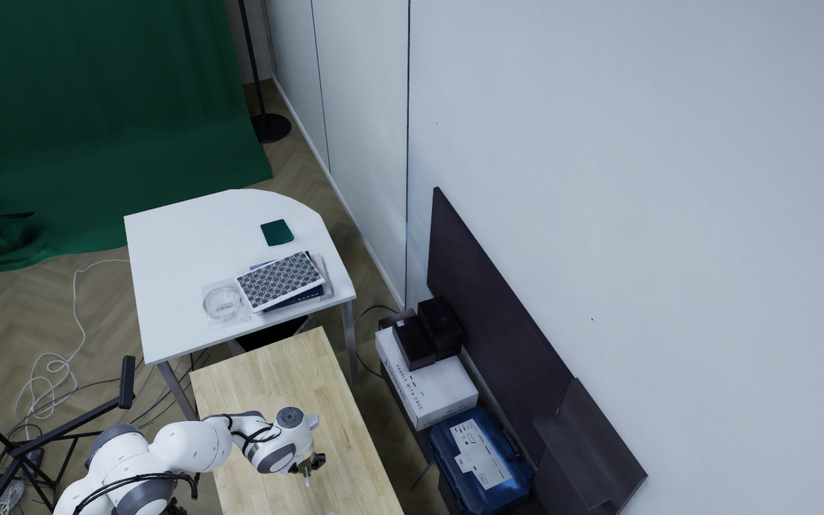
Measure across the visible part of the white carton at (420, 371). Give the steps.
Real size ~ 26.5 cm
Edge pixels: (394, 384), (453, 356)
Apparent size = sqrt((453 - 394)**2 + (384 - 356)**2) = 65 px
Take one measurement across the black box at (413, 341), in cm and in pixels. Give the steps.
Real size ~ 21.2 cm
Edge pixels: (403, 319), (424, 366)
Apparent size = sqrt((424 - 403)**2 + (366 - 319)**2) = 51 px
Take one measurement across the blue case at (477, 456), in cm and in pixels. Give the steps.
Real size ~ 38.4 cm
Edge pixels: (456, 414), (504, 510)
Apparent size = sqrt((504 - 456)**2 + (510 - 414)**2) = 107 px
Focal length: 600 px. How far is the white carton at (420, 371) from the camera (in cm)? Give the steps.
Depth = focal length * real size / apparent size = 600 * 26.5 / 65 = 244.6 cm
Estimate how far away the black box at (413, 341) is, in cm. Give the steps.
Depth = focal length * real size / apparent size = 600 * 21.2 / 51 = 249.4 cm
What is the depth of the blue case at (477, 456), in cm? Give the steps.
Depth = focal length * real size / apparent size = 600 * 38.4 / 107 = 215.3 cm
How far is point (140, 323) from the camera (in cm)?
232.3
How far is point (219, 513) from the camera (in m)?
2.544
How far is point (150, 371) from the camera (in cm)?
300.3
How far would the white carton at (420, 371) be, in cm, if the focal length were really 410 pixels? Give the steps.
Depth = focal length * real size / apparent size = 410 * 26.5 / 65 = 167.2 cm
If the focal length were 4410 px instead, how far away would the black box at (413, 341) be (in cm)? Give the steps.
Depth = focal length * real size / apparent size = 4410 * 21.2 / 51 = 1833.2 cm
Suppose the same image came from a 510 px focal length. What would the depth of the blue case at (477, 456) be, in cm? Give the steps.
Depth = focal length * real size / apparent size = 510 * 38.4 / 107 = 183.0 cm
